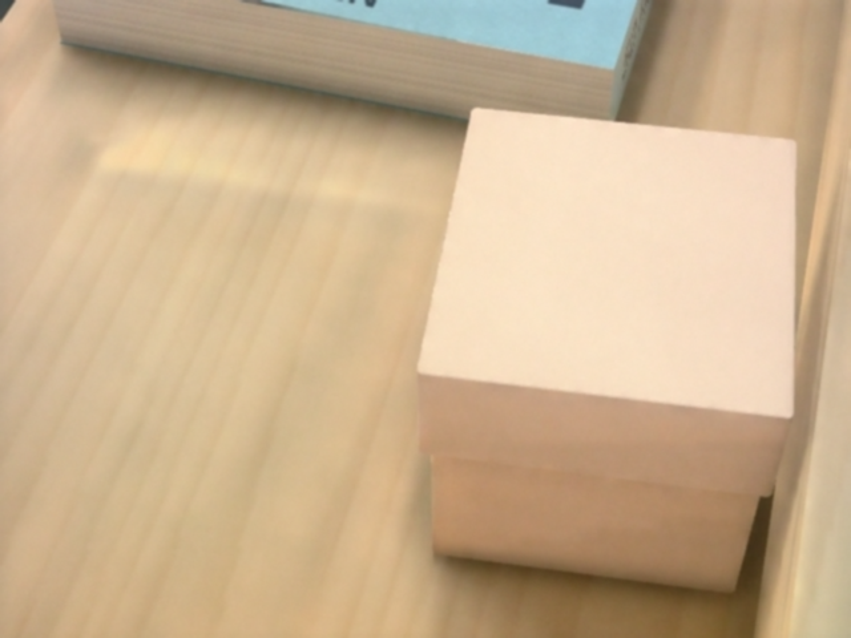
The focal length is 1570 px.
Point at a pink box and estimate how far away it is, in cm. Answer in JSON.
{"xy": [609, 313], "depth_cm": 23.8}
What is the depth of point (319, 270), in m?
0.314
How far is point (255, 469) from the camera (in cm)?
28.2
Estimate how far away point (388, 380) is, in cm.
29.5
